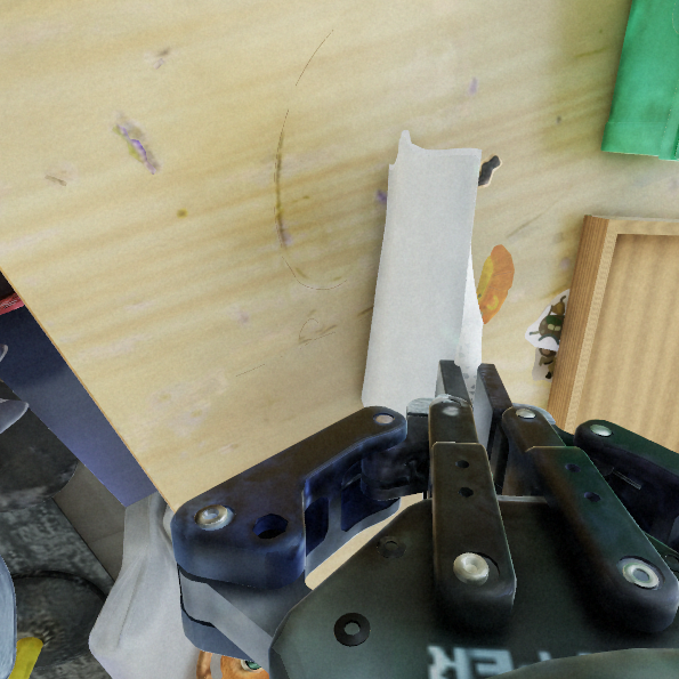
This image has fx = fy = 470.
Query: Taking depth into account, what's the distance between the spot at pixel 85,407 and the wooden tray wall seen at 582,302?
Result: 817 millimeters
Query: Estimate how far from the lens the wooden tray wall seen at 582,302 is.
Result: 288 millimeters
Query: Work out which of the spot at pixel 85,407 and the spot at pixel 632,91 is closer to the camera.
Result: the spot at pixel 632,91
